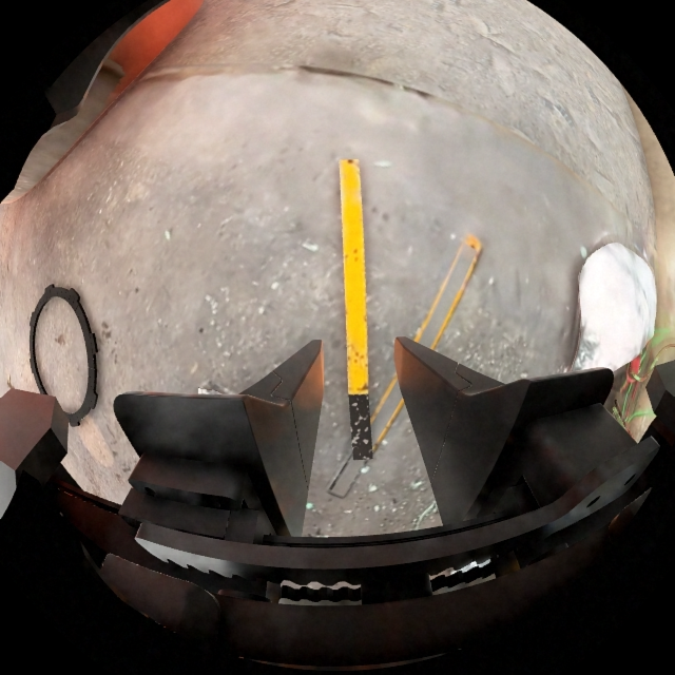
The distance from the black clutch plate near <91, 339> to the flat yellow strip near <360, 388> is 19.2 cm.
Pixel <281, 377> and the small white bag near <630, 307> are 24.1 cm apart.
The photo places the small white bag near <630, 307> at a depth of 12.5 cm.
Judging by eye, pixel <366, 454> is 15.5 cm from the camera.
